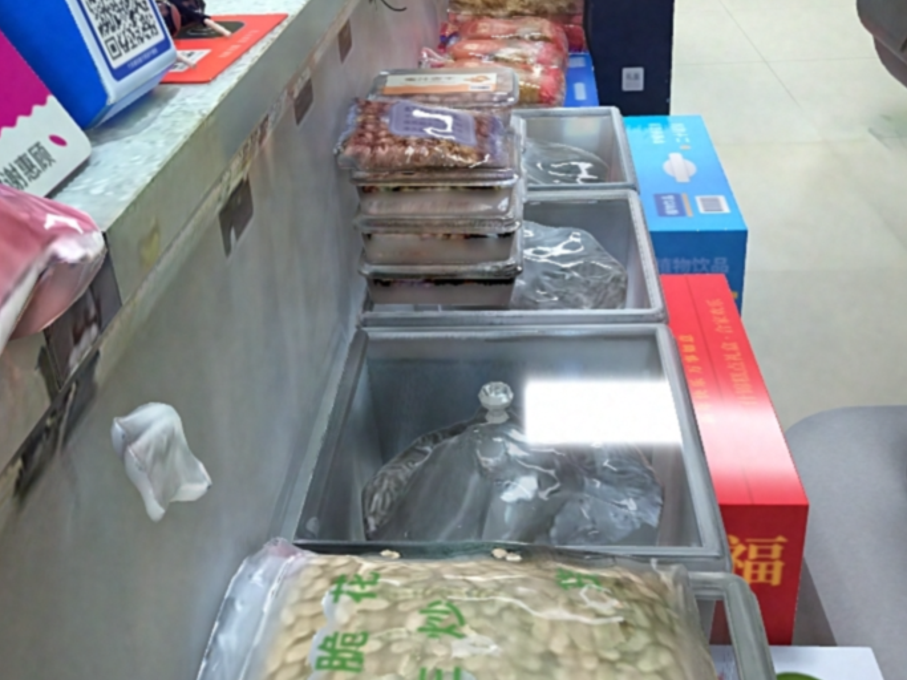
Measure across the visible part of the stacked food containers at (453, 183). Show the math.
Physical size ~ 14.8 cm
Edge pixels: (362, 210), (521, 164)
Size in the image = sqrt((521 - 362)**2 + (210 - 164)**2) = 166 px
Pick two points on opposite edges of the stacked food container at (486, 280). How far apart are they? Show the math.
Physical size ~ 14.6 cm
Edge pixels: (367, 286), (523, 262)
Size in the image = sqrt((523 - 367)**2 + (286 - 262)**2) = 158 px
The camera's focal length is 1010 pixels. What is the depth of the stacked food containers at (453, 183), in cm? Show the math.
Distance from the camera = focal length * physical size / size in the image = 1010 * 14.8 / 166 = 90.0 cm
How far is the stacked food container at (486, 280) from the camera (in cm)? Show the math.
Distance from the camera = focal length * physical size / size in the image = 1010 * 14.6 / 158 = 93.3 cm
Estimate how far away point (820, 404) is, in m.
1.76
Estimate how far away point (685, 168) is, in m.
1.34
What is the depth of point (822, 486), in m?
1.17
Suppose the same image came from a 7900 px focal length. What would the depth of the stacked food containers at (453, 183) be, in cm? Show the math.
Distance from the camera = focal length * physical size / size in the image = 7900 * 14.8 / 166 = 704.3 cm
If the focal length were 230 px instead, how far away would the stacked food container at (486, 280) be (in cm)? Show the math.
Distance from the camera = focal length * physical size / size in the image = 230 * 14.6 / 158 = 21.3 cm
